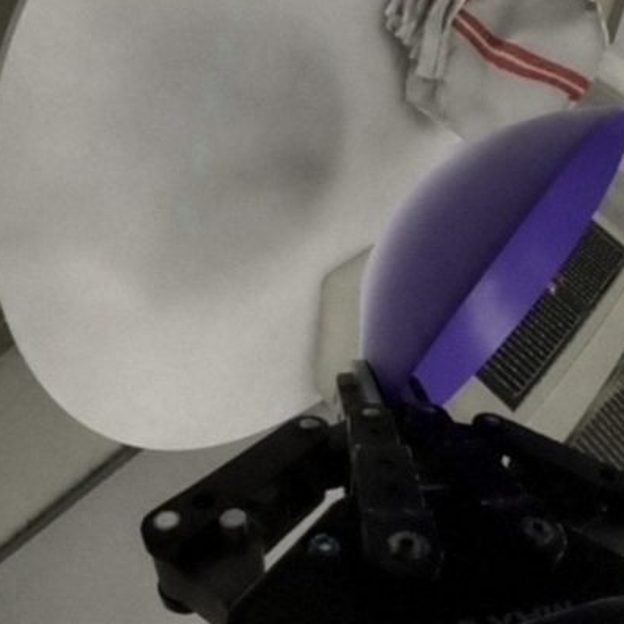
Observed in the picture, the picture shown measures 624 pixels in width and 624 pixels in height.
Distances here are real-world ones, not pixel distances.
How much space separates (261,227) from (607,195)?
1315mm

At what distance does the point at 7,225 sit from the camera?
204 millimetres

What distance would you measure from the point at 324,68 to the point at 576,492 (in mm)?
305

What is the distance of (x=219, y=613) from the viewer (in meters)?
0.067

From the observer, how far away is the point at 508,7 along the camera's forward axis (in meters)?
0.279

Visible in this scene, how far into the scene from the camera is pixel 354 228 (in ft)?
1.569

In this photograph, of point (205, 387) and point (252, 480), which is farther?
point (205, 387)

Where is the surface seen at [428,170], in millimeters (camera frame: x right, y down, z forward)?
(45, -56, 163)

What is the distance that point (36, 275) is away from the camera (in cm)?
24.0

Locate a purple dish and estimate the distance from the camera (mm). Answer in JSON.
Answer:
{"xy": [461, 217], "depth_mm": 124}

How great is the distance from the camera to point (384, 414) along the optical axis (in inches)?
4.70

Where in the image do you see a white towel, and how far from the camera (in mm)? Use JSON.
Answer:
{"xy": [525, 54], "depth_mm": 280}

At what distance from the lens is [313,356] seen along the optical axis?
0.642 meters

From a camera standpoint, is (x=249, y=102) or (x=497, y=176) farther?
(x=249, y=102)

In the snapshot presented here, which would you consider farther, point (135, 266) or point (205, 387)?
point (205, 387)

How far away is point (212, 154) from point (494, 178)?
0.212 m

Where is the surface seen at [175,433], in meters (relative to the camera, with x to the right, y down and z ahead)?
(-0.166, 0.145, 0.504)

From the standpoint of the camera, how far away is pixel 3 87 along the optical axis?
0.514 ft

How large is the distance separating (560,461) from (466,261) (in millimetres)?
58
